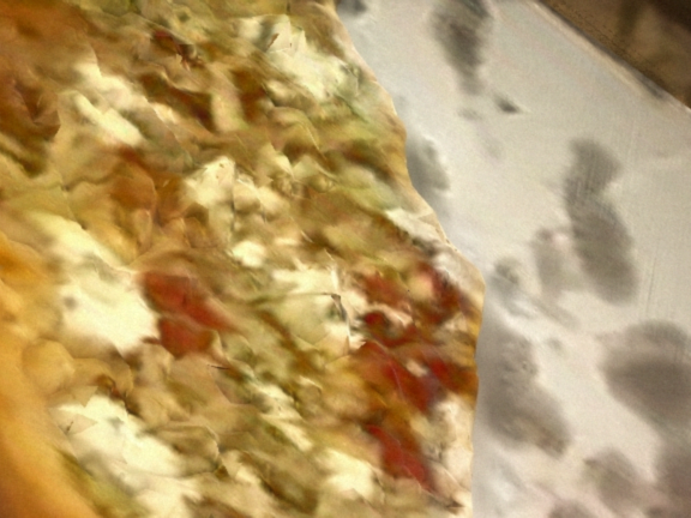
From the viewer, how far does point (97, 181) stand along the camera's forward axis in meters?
0.776

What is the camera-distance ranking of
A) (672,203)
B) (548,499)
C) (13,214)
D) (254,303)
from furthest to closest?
(672,203) > (548,499) > (254,303) > (13,214)

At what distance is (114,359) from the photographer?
73.4cm

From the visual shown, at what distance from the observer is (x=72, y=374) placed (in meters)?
0.724

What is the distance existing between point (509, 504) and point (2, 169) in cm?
19.5

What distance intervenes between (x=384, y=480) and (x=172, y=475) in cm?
7.9

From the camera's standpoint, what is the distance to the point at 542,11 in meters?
1.017

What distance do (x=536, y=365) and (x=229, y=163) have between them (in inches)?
5.38

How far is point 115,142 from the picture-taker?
0.788m

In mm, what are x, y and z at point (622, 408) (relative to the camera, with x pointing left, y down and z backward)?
(-93, 50, -903)

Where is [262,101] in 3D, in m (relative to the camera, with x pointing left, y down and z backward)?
(0.026, -0.050, -0.849)

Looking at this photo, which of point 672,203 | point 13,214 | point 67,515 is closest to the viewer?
point 67,515

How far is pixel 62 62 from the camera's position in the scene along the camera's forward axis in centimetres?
79.7

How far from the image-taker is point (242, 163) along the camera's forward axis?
82.9 cm

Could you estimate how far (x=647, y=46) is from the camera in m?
1.050

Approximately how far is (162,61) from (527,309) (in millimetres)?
156

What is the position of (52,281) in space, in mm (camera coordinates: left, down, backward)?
(80, 6, -737)

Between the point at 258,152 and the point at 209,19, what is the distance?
5.3 centimetres

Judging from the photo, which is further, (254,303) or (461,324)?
(461,324)

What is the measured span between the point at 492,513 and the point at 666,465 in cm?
9.9

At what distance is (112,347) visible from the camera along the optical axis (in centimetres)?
73.5

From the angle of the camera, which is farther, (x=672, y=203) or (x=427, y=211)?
(x=672, y=203)
